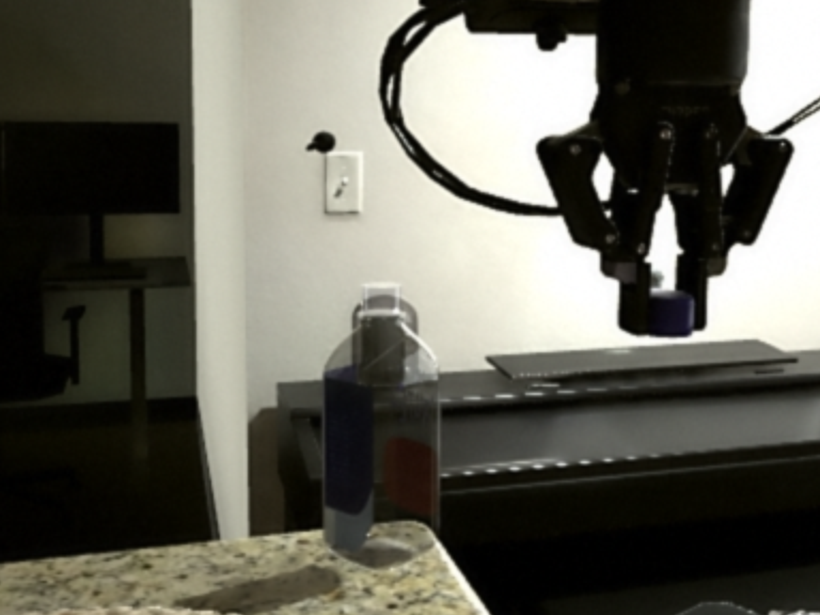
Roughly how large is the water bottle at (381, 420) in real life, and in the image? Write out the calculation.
Physical size ~ 18.1 cm
Edge pixels: (381, 281), (381, 571)
Apparent size = 571 - 281 = 290 px
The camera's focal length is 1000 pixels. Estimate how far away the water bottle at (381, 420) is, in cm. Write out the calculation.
Depth = focal length * physical size / apparent size = 1000 * 18.1 / 290 = 62.4 cm
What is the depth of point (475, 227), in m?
1.949
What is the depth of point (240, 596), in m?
0.599
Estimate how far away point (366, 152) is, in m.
1.878
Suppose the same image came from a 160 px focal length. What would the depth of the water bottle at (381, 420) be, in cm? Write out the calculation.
Depth = focal length * physical size / apparent size = 160 * 18.1 / 290 = 10.0 cm
